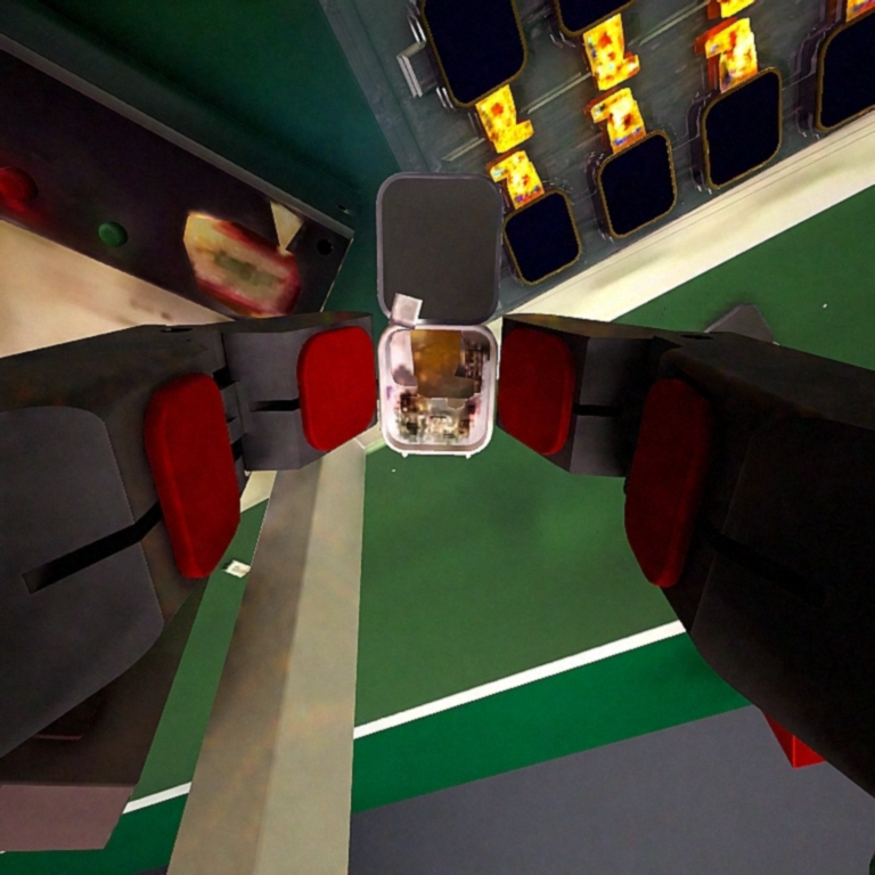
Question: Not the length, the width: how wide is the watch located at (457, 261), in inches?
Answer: The watch located at (457, 261) is approximately 1.2 in in width.

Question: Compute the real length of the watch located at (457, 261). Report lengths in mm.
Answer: The overall length of the watch located at (457, 261) works out to 84 mm.

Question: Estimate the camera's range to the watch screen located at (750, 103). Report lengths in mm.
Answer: From the viewpoint of this photo, the watch screen located at (750, 103) is 195 mm away.

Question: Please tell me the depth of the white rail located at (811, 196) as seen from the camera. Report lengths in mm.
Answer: The estimated depth of the white rail located at (811, 196) from the camera is 235 mm.

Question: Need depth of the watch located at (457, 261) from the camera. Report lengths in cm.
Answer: The watch located at (457, 261) lies at roughly 12.3 cm from the camera.

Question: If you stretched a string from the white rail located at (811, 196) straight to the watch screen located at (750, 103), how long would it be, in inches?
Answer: The white rail located at (811, 196) and the watch screen located at (750, 103) are 3.0 in apart.

